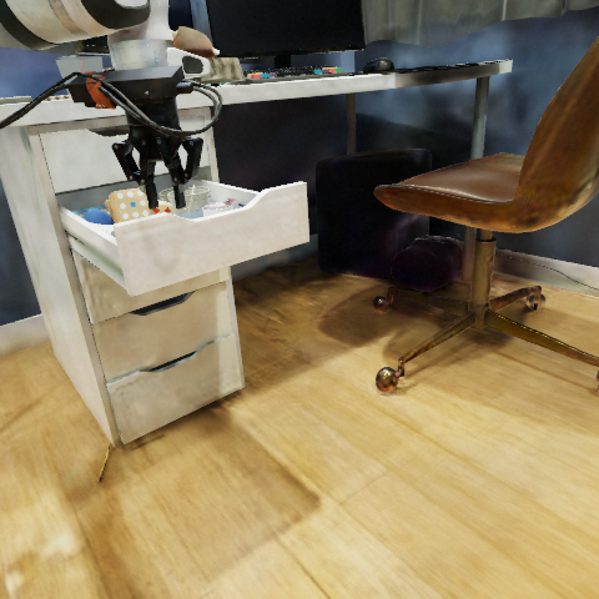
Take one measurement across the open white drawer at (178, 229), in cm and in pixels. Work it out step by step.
Actual size ≈ 42.2 cm
Edge pixels: (73, 249), (307, 205)
Size in the image = √((307 − 73)² + (249 − 205)²) = 238 px
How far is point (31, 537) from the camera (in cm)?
91.4
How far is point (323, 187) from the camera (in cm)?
188.6
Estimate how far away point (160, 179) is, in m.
1.177
